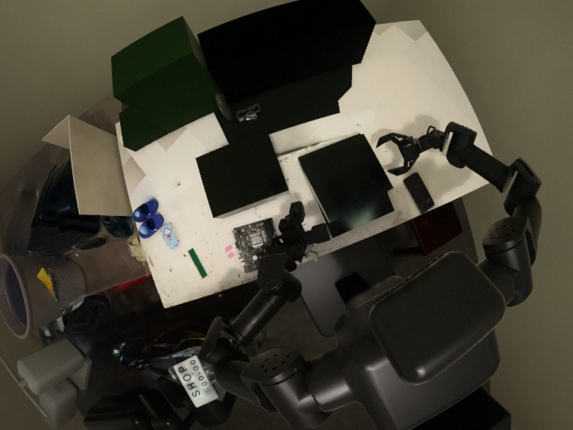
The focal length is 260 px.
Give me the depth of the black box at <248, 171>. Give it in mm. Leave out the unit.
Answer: 904
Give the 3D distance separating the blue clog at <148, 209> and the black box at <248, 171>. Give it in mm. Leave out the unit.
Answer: 524
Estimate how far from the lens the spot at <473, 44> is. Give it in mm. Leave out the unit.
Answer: 950
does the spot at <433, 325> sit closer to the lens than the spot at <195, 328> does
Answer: yes
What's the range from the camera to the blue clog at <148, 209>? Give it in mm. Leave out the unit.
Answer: 1047
